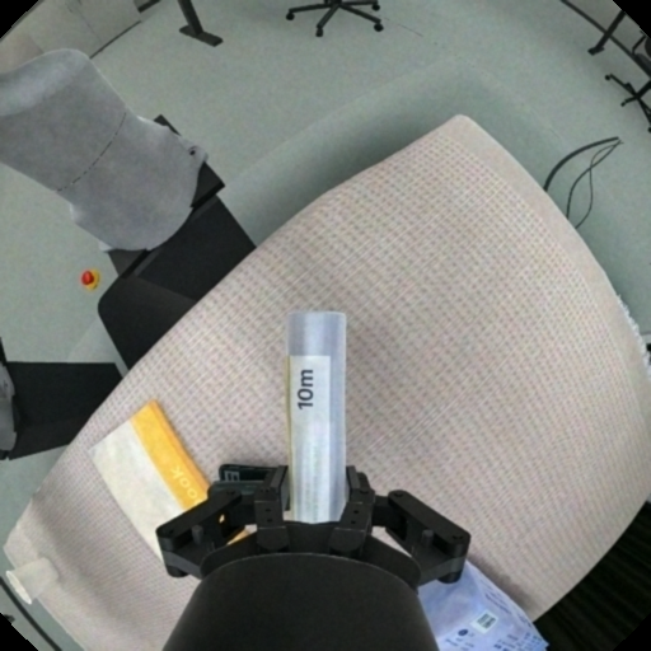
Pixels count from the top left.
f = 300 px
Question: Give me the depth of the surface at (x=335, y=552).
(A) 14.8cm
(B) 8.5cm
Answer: (B) 8.5cm

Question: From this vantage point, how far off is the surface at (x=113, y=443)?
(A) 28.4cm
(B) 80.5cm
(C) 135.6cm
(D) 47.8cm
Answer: (A) 28.4cm

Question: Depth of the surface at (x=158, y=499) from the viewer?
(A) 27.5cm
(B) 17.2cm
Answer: (A) 27.5cm

